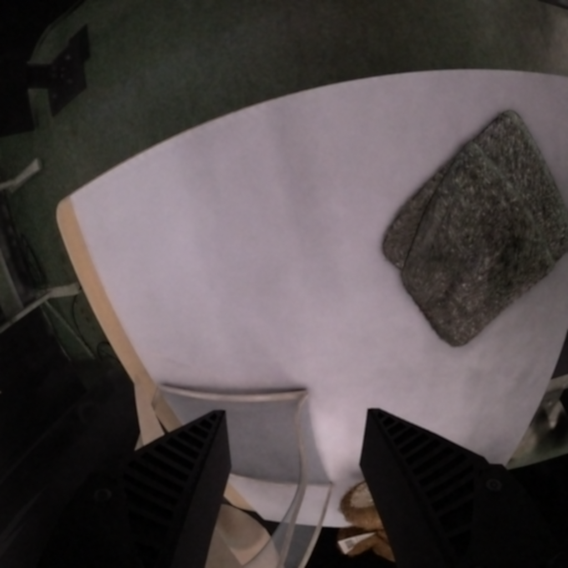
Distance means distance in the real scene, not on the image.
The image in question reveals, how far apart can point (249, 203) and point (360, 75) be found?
0.684 m

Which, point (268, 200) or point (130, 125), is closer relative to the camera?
point (268, 200)

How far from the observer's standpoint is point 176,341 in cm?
30.3

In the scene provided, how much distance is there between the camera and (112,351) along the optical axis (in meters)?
1.428

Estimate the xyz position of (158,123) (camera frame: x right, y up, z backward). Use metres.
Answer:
(-0.423, 0.541, -0.792)

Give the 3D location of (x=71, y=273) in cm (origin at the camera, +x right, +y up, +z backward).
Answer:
(-114.0, 5.8, -123.2)

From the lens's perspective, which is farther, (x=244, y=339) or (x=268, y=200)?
(x=244, y=339)

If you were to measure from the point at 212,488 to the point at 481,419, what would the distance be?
1.104 ft

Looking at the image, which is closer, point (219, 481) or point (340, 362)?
point (219, 481)

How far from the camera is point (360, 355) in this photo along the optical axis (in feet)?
0.824

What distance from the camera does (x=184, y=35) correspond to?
631mm

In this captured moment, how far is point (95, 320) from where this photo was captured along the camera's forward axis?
1.342 metres

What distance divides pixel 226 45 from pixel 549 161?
88.6 centimetres

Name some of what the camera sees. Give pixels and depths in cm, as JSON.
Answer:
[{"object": "grey textured cloth", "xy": [457, 215], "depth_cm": 17.1}]

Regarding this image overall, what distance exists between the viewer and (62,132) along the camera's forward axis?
87.4cm

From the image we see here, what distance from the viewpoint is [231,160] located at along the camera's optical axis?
19.9 cm

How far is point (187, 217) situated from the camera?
0.229 metres

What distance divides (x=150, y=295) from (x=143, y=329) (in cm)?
5.6
